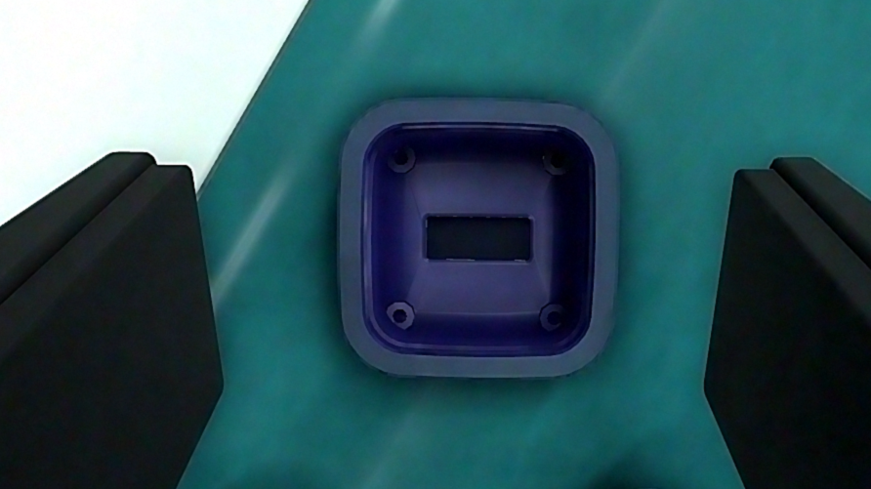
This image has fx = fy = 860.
Where do I need to move, side to side and up and down, to be pointing at the point at [774, 106]?
A: left by 3.9 cm, up by 0.6 cm
B: right by 3.9 cm, up by 0.6 cm
B
What lateral offset separates the dark square housing at [513, 283] from the gripper's fingertips?
right by 0.6 cm
Give me the range from the camera to the dark square housing at [513, 283].
A: 10.8 cm
B: 19.3 cm
C: 34.5 cm
A
How far forward along the approach axis does the point at [774, 106] sit relative to the gripper's fingertips?
A: 4.0 cm
B: 7.9 cm
A
